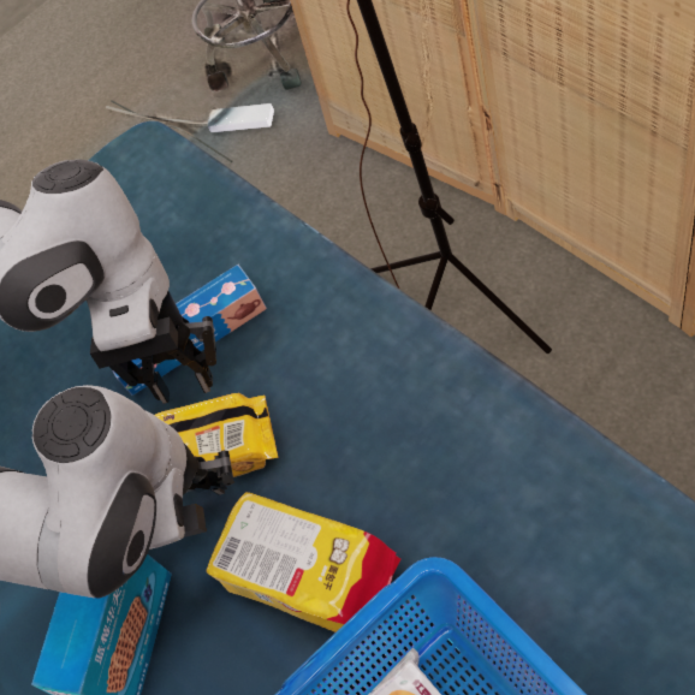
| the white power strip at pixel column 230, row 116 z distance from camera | 8.7 ft |
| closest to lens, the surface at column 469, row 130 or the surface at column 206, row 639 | The surface at column 206, row 639 |
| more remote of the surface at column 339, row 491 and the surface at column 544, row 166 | The surface at column 544, row 166 |
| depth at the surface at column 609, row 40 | 5.2 ft |
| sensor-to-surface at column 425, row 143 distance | 7.5 ft |
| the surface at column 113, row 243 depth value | 3.4 ft |
